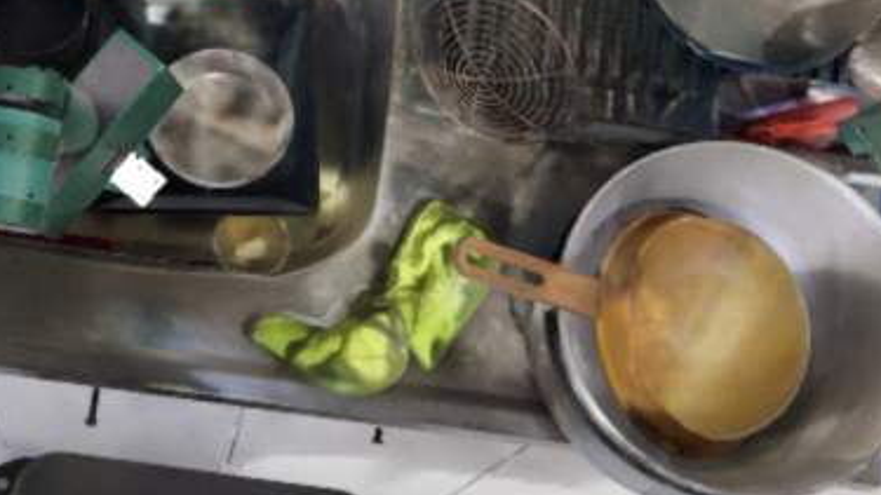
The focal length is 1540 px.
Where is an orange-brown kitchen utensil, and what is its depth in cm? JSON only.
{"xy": [715, 357], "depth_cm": 103.4}
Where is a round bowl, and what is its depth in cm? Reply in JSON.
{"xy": [200, 137], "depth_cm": 135.3}
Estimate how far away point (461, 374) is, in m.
1.180
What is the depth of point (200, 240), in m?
1.330
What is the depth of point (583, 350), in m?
1.151
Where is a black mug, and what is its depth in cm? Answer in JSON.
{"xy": [38, 31], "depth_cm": 137.3}
